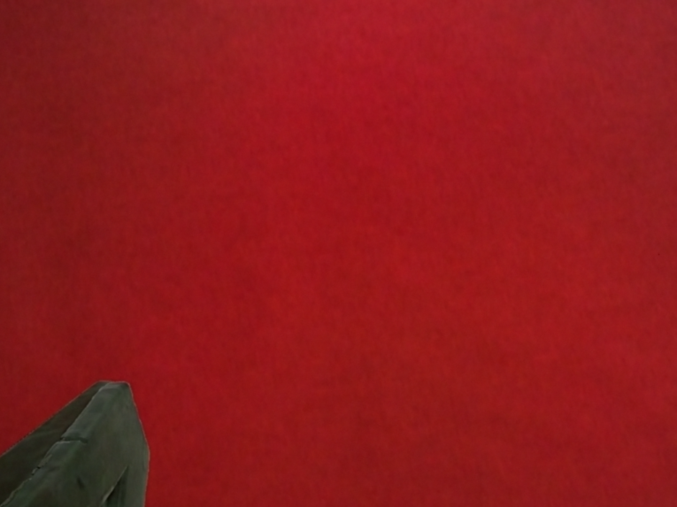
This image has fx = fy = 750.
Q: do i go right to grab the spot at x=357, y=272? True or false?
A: false
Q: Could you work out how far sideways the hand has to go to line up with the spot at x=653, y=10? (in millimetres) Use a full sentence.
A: The side offset from the fingertips to the spot at x=653, y=10 works out to 113 millimetres to the right.
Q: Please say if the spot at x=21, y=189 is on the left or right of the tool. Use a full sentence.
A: Horizontally, the spot at x=21, y=189 is offset from the gripper to the left.
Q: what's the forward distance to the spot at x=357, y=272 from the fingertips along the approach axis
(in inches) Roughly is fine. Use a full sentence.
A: Only counting the approach direction, the spot at x=357, y=272 is forward of the fingertip plane by 7 inches.
